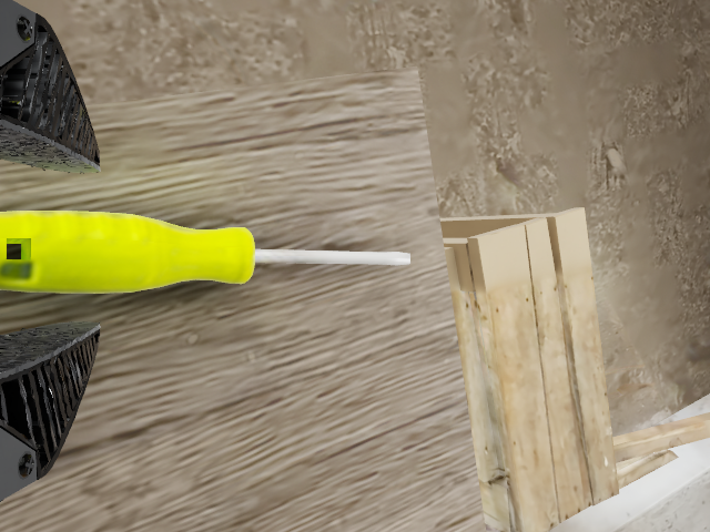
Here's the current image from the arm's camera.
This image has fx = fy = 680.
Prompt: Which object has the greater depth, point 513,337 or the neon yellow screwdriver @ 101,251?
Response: Point 513,337.

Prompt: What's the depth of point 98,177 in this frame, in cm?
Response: ~23.6 centimetres.

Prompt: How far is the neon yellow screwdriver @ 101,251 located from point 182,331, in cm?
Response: ~5.3 centimetres.

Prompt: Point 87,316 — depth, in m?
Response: ~0.235 metres.

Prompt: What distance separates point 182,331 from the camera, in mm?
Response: ~252 millimetres.

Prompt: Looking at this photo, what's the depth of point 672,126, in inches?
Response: ~63.2 inches.

